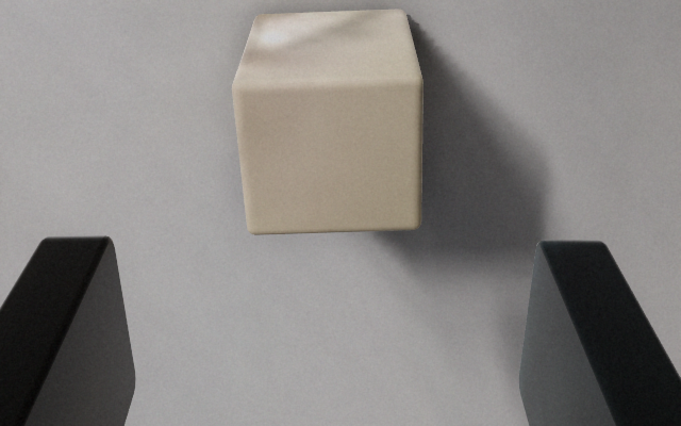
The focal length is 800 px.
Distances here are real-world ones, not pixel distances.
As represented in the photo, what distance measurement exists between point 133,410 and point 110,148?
76 mm

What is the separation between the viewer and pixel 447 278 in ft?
0.62

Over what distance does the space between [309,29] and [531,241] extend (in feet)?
0.24

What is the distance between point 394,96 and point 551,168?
0.211 feet

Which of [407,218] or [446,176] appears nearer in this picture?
[407,218]

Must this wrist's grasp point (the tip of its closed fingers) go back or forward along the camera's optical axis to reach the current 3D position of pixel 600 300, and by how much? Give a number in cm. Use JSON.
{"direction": "back", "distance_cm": 1.8}

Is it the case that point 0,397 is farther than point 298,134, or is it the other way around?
point 298,134

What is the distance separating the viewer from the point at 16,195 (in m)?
0.18

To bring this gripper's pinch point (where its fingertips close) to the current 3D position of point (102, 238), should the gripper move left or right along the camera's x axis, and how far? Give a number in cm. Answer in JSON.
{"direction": "left", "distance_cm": 2.3}

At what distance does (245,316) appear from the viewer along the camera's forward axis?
19.6 centimetres

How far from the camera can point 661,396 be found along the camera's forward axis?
0.209ft

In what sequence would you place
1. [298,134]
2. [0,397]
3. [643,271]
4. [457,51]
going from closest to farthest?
[0,397], [298,134], [457,51], [643,271]

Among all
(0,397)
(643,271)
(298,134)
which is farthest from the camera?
(643,271)

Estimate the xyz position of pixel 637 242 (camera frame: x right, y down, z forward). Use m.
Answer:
(0.069, 0.007, 0.185)

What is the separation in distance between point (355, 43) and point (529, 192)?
61mm

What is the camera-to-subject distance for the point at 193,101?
16.8cm

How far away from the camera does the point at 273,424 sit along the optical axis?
213mm

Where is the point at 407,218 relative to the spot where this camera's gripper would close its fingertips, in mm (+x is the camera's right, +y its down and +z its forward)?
(13, -9, 42)

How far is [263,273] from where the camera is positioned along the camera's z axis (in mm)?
189

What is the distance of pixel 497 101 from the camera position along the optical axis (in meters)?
0.17

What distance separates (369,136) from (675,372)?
71mm

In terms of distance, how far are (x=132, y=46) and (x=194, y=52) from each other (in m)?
0.01

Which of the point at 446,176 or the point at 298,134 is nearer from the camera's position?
the point at 298,134

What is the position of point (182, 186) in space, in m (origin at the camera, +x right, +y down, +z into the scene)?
(-0.035, -0.006, 0.178)

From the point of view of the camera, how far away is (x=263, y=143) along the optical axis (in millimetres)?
128

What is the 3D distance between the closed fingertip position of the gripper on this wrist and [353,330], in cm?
10.6

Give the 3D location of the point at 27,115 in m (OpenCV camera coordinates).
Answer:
(-0.066, -0.021, 0.170)
